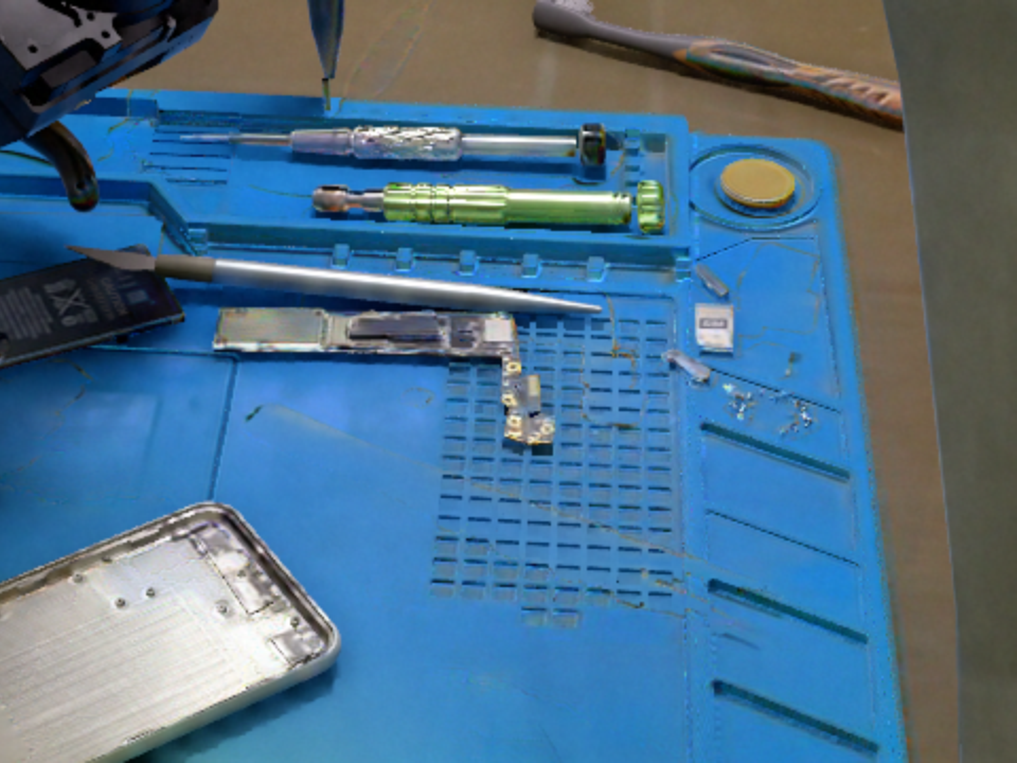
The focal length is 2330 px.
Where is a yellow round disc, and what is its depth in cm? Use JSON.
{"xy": [763, 191], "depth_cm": 71.7}
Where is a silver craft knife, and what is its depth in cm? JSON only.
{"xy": [246, 278], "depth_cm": 68.0}
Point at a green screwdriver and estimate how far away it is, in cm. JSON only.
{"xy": [465, 204], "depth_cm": 70.3}
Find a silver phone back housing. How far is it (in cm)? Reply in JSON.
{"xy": [24, 687], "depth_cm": 56.6}
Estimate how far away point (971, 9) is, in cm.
26.9
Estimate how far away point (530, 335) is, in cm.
67.3
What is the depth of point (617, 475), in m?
0.627
